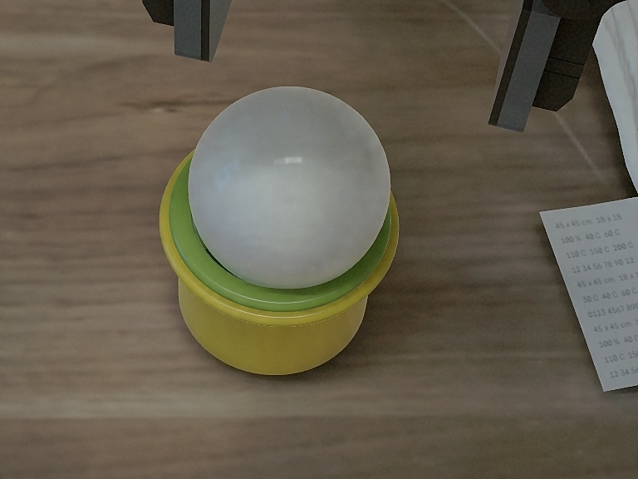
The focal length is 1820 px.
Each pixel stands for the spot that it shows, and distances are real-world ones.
From the spot at (622, 450) to the spot at (54, 419) it is 134 mm.
The camera depth at the spot at (33, 372) is 431 mm.
In this image, the depth of the spot at (622, 450) is roughly 431 mm.
